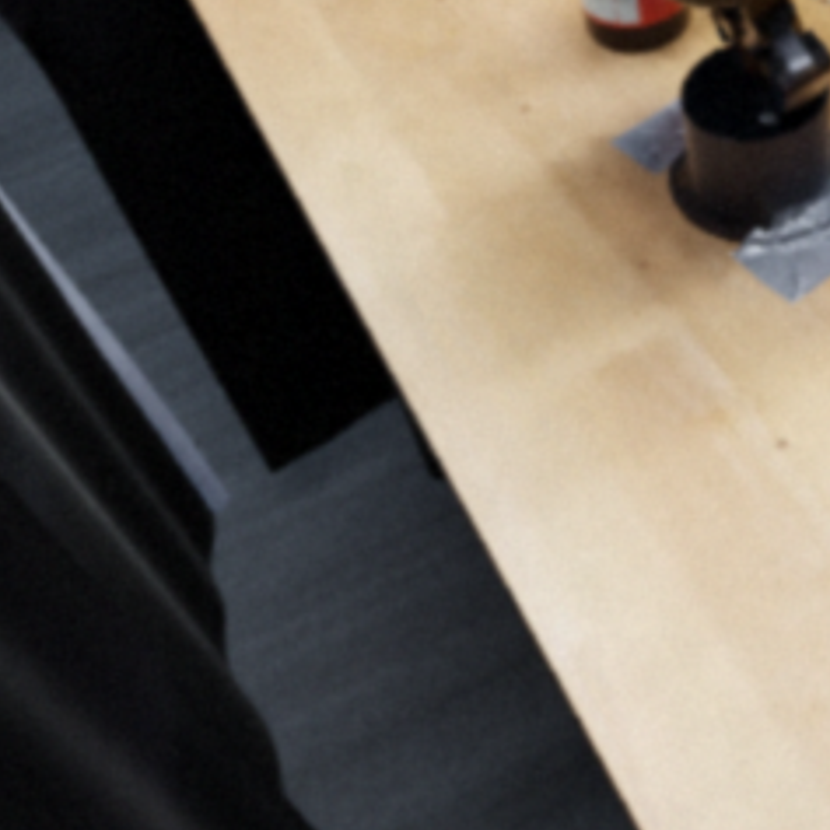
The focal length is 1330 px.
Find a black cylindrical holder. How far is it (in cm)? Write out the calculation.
Pixel: (716, 176)
Opposite edges: (683, 127), (829, 179)
Span in pixels = sqrt((829 - 683)^2 + (179 - 127)^2) = 155 px
Actual span ≈ 8.5 cm
Depth = focal length * actual span / span in pixels = 1330 * 8.5 / 155 = 72.9 cm
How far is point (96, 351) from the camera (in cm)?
143.3
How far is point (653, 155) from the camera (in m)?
0.780
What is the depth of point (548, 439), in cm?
66.9
